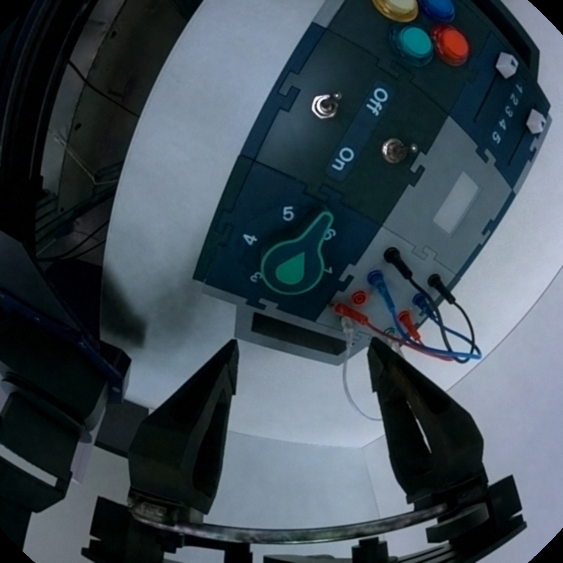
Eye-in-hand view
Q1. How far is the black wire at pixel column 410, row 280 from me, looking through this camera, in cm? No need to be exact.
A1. 15

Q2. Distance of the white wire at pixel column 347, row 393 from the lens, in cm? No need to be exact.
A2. 17

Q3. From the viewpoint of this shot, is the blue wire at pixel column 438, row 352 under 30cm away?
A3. yes

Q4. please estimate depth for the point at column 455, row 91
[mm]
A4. 116

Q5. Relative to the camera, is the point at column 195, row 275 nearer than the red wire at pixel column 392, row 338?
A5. no

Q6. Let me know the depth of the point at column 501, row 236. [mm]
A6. 276

